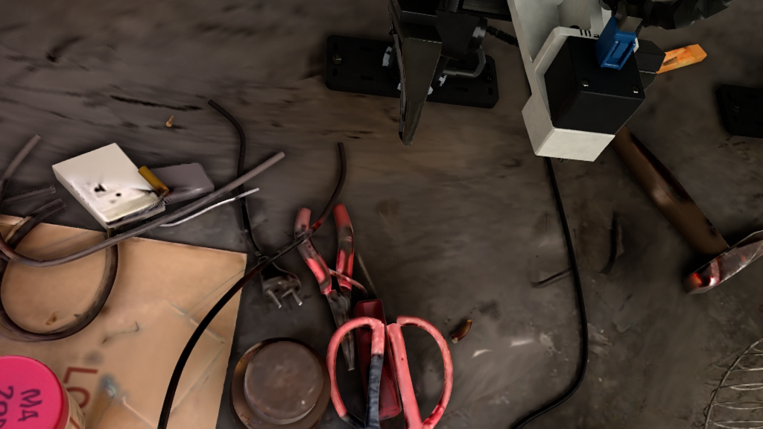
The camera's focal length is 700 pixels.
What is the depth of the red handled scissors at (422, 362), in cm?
59.5
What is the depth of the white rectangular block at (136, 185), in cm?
66.1
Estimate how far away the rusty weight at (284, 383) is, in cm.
57.4
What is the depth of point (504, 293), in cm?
71.2
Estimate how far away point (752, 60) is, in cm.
94.4
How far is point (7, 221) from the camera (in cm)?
63.1
